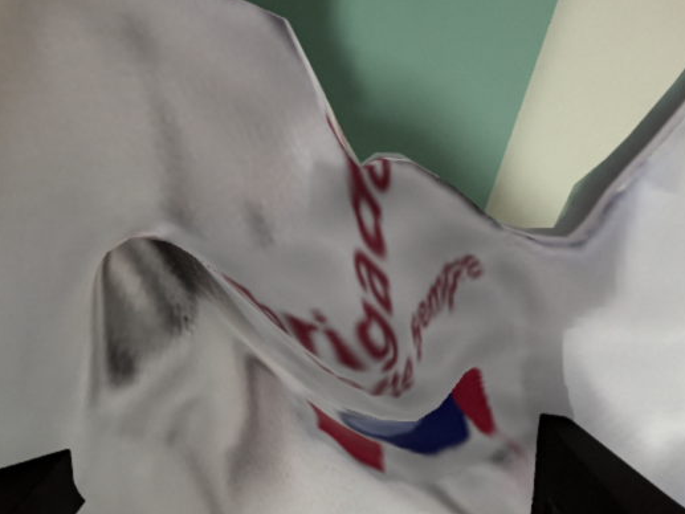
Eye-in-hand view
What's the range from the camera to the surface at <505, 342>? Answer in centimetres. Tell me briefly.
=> It's 9.9 cm away.
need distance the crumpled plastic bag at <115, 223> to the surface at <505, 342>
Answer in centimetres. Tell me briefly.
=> approx 5.3 cm
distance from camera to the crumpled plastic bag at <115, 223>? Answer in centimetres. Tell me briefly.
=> Looks like 7.6 cm.
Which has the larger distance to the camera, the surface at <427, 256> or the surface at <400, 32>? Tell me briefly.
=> The surface at <400, 32>, by depth.
